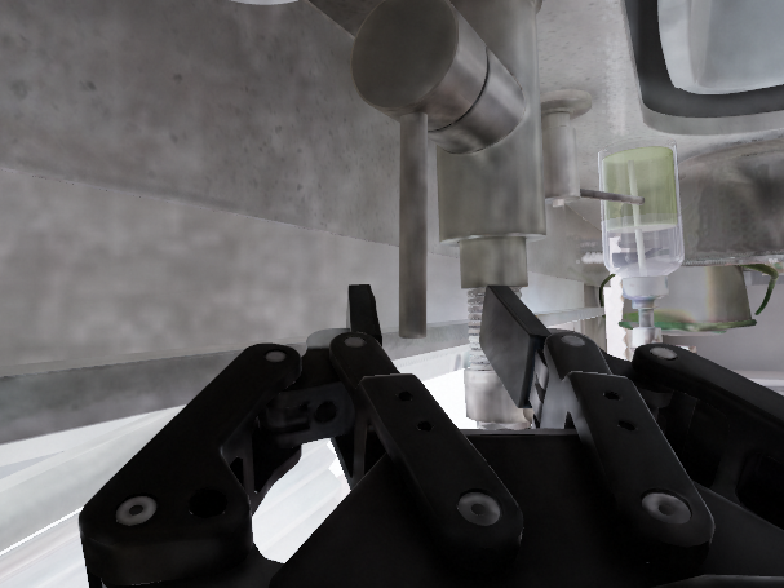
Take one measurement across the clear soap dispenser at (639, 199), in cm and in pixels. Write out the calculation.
True span: about 12.4 cm
Opposite edges: (635, 138), (645, 276)
Span in the image = sqrt((645 - 635)^2 + (276 - 138)^2) = 138 px
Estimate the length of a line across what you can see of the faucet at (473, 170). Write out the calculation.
True span: about 4.7 cm
Opposite edges: (436, 171), (543, 169)
Span in the image = sqrt((543 - 436)^2 + (171 - 169)^2) = 107 px
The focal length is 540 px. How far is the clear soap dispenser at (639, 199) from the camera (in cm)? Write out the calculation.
Depth = focal length * true span / span in the image = 540 * 12.4 / 138 = 48.5 cm
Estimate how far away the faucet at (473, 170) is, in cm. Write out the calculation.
Depth = focal length * true span / span in the image = 540 * 4.7 / 107 = 23.7 cm
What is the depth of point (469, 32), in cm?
18.3
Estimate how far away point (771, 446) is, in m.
0.10
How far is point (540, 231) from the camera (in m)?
0.24
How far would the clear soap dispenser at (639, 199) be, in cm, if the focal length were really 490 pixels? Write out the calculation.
Depth = focal length * true span / span in the image = 490 * 12.4 / 138 = 44.0 cm
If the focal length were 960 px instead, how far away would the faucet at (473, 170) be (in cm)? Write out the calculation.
Depth = focal length * true span / span in the image = 960 * 4.7 / 107 = 42.2 cm
